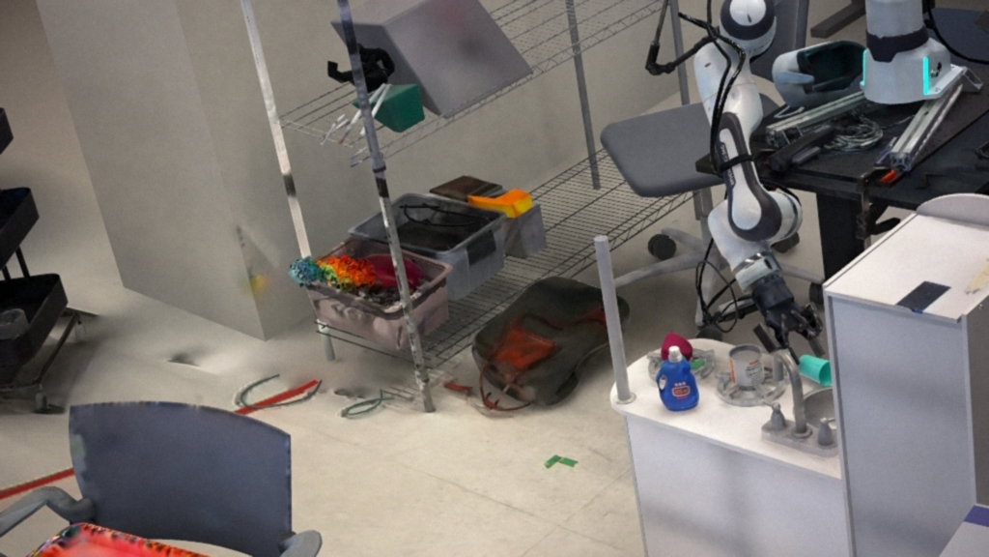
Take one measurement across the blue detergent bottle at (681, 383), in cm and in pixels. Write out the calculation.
Actual span: about 7.4 cm
Edges: (658, 389), (695, 380)
Apparent span = sqrt((695 - 658)^2 + (389 - 380)^2) = 38 px
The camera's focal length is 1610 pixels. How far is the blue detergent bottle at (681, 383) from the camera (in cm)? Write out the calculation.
Distance = focal length * actual span / apparent span = 1610 * 7.4 / 38 = 313.5 cm
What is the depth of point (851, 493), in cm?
281.3
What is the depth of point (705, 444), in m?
3.012
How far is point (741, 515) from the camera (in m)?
3.031
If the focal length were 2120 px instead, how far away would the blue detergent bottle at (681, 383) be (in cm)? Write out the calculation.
Distance = focal length * actual span / apparent span = 2120 * 7.4 / 38 = 412.8 cm
